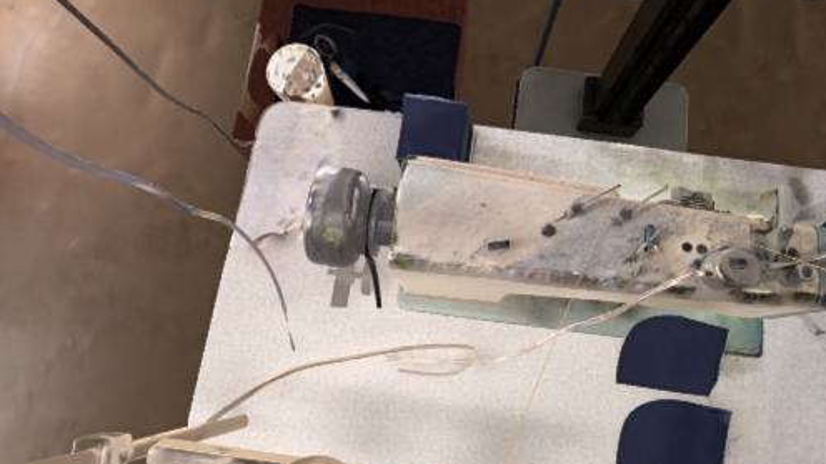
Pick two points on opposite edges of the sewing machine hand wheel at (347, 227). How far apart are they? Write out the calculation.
Actual size ≈ 10.7 cm
Edges: (341, 267), (356, 169)
Size in pixels = √((356 - 341)² + (267 - 169)²) = 99 px
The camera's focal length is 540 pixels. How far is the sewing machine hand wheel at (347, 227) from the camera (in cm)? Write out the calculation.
Distance = focal length × actual size / size in pixels = 540 × 10.7 / 99 = 58.4 cm
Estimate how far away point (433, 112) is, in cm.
73.6
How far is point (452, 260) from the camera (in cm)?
52.9
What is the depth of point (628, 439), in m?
0.723
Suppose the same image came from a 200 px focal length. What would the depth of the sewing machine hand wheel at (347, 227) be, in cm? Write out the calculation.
Distance = focal length × actual size / size in pixels = 200 × 10.7 / 99 = 21.6 cm
